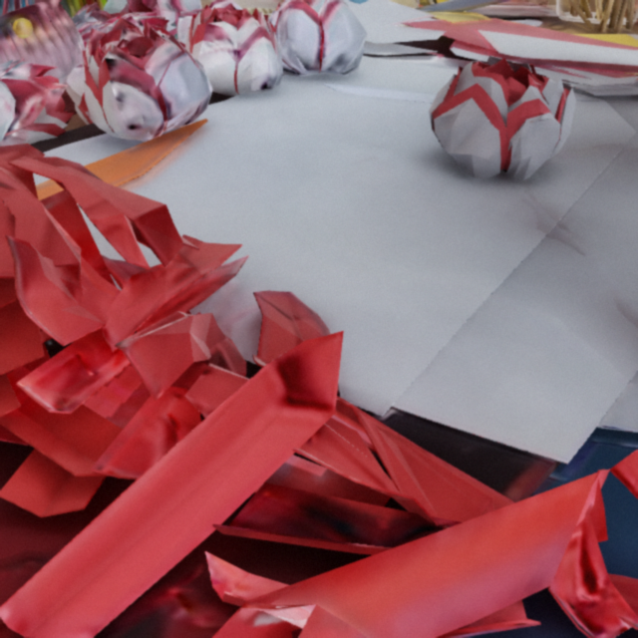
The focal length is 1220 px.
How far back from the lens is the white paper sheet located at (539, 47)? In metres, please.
0.714
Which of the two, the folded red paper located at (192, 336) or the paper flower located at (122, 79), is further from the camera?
paper flower
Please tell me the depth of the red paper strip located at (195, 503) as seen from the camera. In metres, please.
0.263
